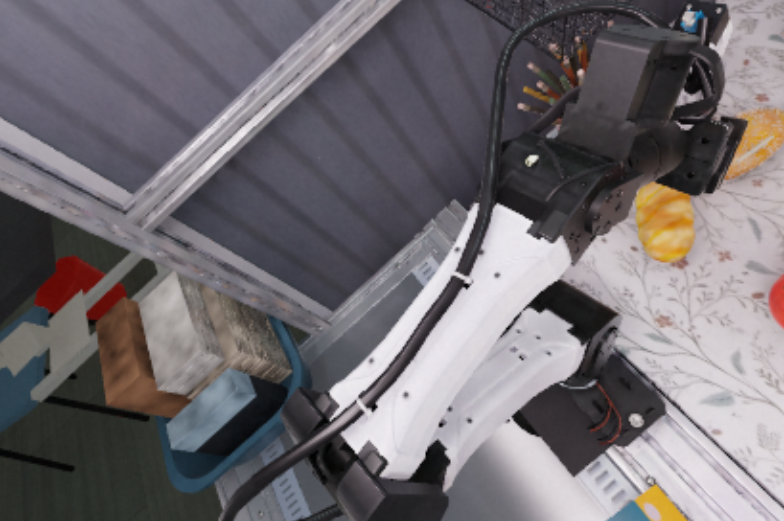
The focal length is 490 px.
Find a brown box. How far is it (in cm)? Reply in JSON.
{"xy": [138, 380], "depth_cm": 65.0}
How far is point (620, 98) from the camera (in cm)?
31.5
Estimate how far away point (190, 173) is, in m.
0.49
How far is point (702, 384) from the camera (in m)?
0.52
